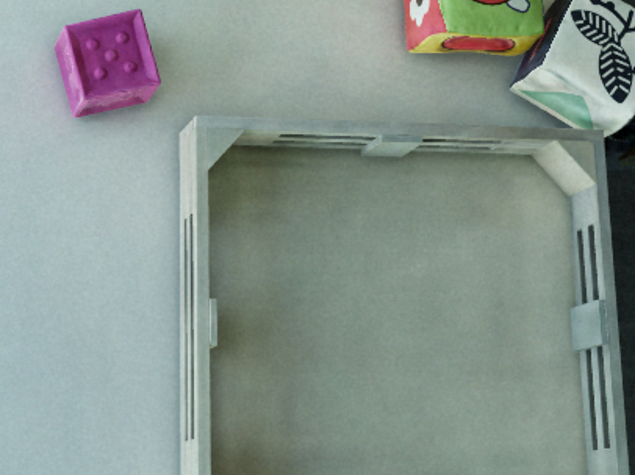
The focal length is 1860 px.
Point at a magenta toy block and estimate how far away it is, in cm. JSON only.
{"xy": [122, 72], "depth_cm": 126.7}
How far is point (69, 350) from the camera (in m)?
1.25
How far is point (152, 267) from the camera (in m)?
1.28
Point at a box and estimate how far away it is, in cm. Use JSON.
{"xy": [452, 374], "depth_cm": 130.8}
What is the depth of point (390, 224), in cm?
132.9
